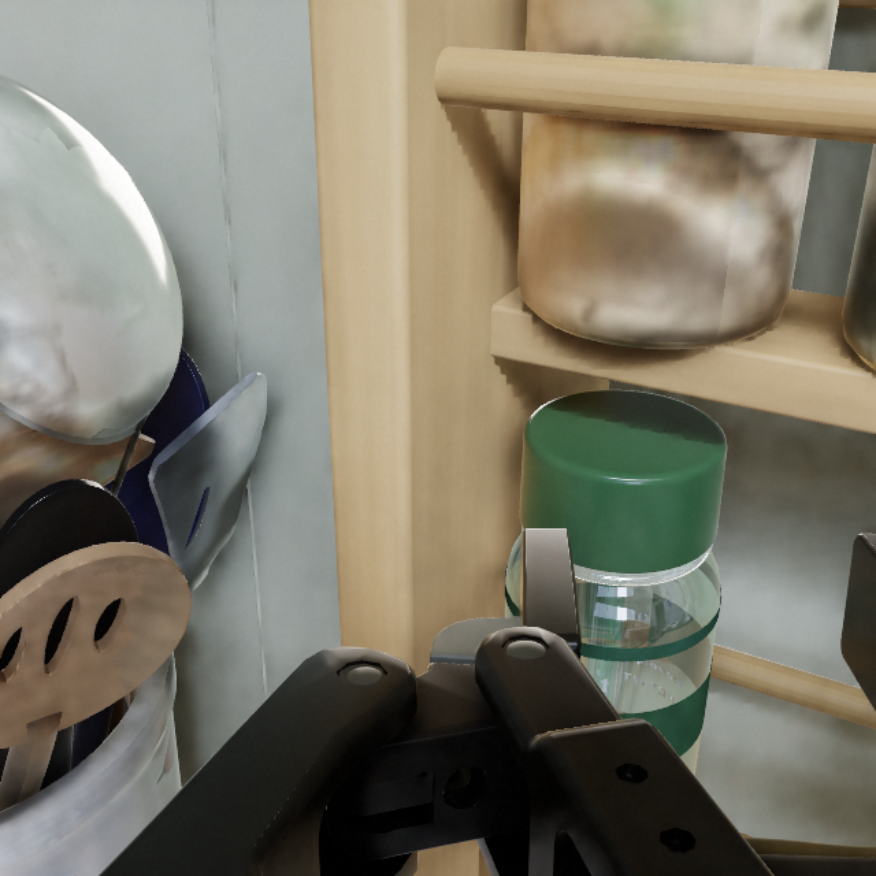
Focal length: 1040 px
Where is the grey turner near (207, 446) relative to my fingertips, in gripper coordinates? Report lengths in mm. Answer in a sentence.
The TCP reaches the grey turner near (207, 446) after a tool-frame translation of 110 millimetres left, 15 millimetres down and 107 millimetres forward.
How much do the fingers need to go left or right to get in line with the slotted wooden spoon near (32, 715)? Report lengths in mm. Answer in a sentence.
Relative to the jaws, the side-to-side position of the slotted wooden spoon near (32, 715) is 146 millimetres left.
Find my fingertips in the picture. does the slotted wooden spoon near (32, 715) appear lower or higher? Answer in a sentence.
The slotted wooden spoon near (32, 715) is lower in the picture.
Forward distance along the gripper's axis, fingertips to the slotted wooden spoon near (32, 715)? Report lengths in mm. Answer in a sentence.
The forward offset of the slotted wooden spoon near (32, 715) from the gripper's fingertips along the gripper's pointing direction is 62 millimetres.
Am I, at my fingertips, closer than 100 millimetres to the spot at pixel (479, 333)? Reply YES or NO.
YES
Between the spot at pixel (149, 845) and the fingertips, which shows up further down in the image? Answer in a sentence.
The spot at pixel (149, 845) is further down in the image.
